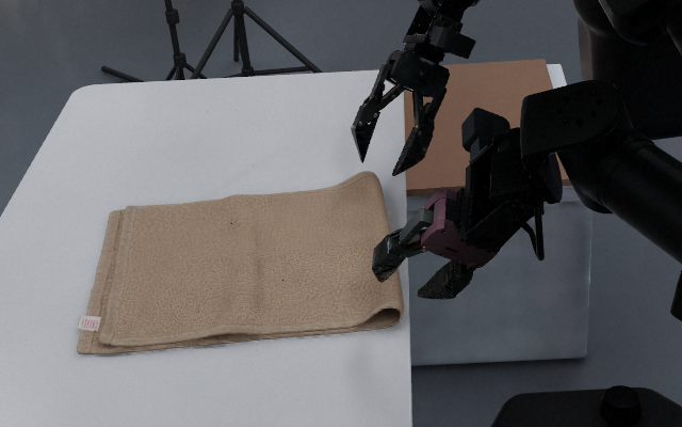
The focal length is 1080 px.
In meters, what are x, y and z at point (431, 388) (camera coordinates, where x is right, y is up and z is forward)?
(0.198, -0.384, 2.376)

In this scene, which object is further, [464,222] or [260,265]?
[260,265]

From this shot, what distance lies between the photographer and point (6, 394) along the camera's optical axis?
1245 millimetres

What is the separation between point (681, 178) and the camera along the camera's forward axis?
96.1 cm

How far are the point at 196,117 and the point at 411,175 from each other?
1.832 ft

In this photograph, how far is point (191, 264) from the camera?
142.4 centimetres

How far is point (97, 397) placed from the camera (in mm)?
1228

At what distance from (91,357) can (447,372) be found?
4.132 ft

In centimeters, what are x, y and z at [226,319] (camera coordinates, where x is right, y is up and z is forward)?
(-13.8, -12.8, 130.3)

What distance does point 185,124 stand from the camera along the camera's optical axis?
181.1 cm

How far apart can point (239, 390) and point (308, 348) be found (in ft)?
0.337

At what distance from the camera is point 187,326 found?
4.287 ft

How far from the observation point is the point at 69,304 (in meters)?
1.388

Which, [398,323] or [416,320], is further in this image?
[416,320]

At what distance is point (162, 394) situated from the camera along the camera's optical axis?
1.225 metres

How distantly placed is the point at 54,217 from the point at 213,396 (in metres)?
0.500

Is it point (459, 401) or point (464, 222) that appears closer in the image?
point (464, 222)
